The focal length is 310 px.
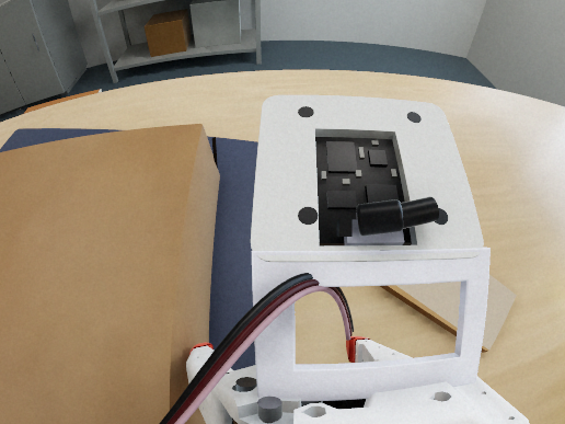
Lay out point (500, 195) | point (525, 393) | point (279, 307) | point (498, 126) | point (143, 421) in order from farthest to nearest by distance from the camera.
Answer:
point (498, 126), point (500, 195), point (525, 393), point (143, 421), point (279, 307)

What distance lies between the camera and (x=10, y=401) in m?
0.08

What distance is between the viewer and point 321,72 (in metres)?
0.34

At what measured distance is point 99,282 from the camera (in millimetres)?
124

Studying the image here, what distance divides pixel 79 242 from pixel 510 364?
0.27 meters

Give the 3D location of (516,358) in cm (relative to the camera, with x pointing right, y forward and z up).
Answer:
(15.5, 14.6, -9.6)

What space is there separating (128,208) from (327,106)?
0.12 m

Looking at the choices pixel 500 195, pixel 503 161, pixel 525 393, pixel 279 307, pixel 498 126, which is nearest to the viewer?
pixel 279 307

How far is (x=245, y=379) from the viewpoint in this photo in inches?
2.37

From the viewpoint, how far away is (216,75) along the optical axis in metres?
0.34

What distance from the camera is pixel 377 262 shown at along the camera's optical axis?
0.179 feet

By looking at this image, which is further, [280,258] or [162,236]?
[162,236]

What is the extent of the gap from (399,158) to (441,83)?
370 mm

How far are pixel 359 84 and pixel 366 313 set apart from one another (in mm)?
261

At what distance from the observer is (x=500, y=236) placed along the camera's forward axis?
20.4cm

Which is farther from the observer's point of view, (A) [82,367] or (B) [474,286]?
(A) [82,367]

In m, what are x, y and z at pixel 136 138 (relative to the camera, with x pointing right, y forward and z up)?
(-0.096, 0.184, 0.049)

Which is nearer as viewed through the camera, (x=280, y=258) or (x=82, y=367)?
(x=280, y=258)

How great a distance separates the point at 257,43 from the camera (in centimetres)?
173.0

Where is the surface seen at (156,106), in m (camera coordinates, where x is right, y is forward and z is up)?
(-0.135, 0.298, 0.113)

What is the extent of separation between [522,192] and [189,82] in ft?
1.23

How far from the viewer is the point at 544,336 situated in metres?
0.15

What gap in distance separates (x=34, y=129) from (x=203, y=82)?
0.733ft
